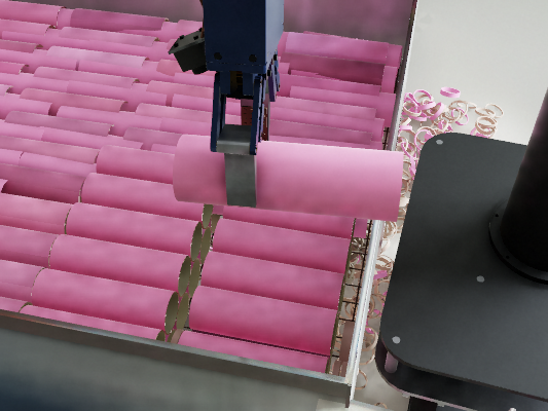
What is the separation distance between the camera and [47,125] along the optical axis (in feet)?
3.652

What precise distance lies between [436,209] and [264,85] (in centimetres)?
88.2

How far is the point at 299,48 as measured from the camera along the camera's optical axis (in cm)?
122.4

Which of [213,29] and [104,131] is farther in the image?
[104,131]

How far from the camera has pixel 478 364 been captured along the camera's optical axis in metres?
1.130

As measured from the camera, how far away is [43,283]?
878 mm

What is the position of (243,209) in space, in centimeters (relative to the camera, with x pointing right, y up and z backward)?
(-4.0, -0.5, -94.5)

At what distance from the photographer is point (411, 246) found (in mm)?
1275

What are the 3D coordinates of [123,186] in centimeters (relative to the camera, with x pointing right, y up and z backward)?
(-20.1, 2.5, -97.1)

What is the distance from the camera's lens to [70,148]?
3.546 ft

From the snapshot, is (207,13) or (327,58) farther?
(327,58)

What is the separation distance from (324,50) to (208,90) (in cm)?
21.4

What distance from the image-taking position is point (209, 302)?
0.853 meters

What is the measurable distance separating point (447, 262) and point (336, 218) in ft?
1.307

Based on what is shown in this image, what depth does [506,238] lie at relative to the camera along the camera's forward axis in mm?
1246

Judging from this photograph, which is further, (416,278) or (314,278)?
(416,278)

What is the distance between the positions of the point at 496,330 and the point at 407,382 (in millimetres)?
170
